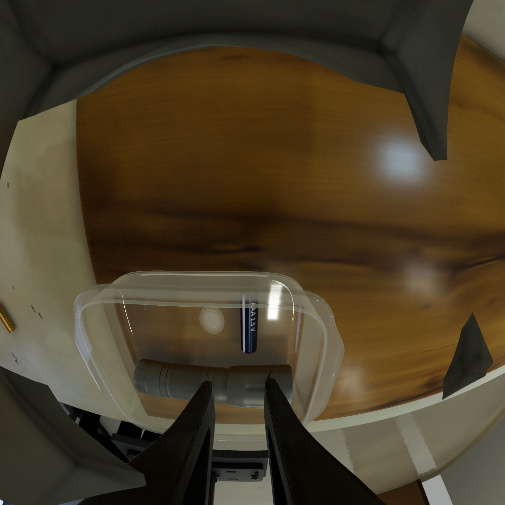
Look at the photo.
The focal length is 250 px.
The gripper tips — how far from the grey cylinder located at 141,375? Tell me briefly.

About 8.8 cm.

The gripper tips — how far from the dark blue battery located at 251,346? Tell me briefly.

About 5.1 cm.

The gripper tips — how far from point 171,258? Tell me briefly.

About 8.0 cm.

The gripper tips — how far from point 299,58? Tell me briefly.

About 15.9 cm.

The gripper tips — how far from point 20,299? Tell me briefly.

About 23.9 cm.

